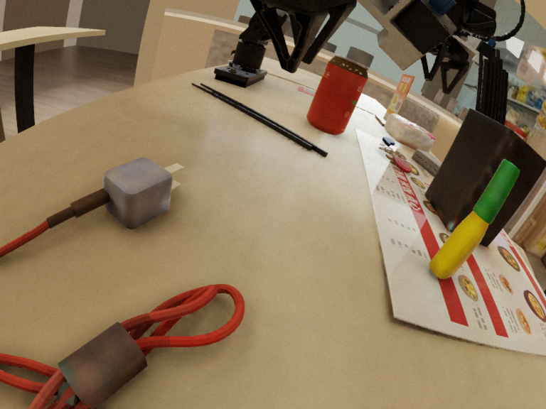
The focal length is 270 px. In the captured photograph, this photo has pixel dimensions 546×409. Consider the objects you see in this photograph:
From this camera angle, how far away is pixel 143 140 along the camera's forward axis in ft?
0.690

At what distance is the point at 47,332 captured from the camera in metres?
0.072

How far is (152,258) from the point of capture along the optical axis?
4.82 inches

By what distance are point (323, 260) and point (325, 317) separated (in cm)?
4.1

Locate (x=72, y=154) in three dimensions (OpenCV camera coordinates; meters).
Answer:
(-0.150, -0.037, 0.163)

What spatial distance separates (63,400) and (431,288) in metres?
0.210

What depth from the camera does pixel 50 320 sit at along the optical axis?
7.6 cm

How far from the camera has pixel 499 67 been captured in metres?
0.241

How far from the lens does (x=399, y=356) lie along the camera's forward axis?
0.382 feet

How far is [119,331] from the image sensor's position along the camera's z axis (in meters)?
0.071

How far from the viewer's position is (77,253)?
0.106 m

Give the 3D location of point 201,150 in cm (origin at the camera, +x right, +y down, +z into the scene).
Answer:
(-6.2, -4.7, 22.6)

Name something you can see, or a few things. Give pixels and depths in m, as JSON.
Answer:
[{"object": "keychain", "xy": [403, 167], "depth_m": 0.363}, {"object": "red charging cable", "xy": [98, 373], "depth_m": 0.057}, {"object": "grey charger", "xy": [141, 195], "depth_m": 0.123}, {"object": "red drink can", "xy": [326, 112], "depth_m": 0.368}, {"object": "usb lead plug", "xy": [62, 216], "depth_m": 0.106}]

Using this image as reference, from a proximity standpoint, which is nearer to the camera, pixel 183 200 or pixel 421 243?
pixel 183 200

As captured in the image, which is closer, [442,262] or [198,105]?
[442,262]

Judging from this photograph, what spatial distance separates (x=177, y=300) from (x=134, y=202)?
53 millimetres

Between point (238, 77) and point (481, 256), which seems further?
point (238, 77)

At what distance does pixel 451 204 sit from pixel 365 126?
0.331m
